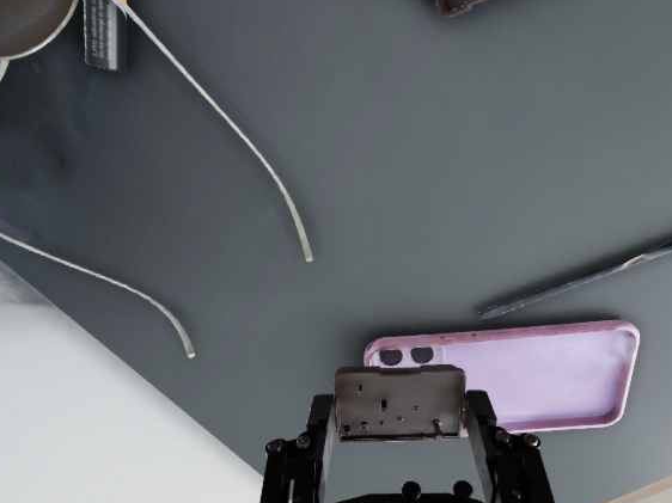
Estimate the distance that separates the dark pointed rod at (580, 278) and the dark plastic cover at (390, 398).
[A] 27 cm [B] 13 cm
B
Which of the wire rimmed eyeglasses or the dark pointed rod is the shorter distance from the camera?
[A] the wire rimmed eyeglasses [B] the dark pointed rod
A
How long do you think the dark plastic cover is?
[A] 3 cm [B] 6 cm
B
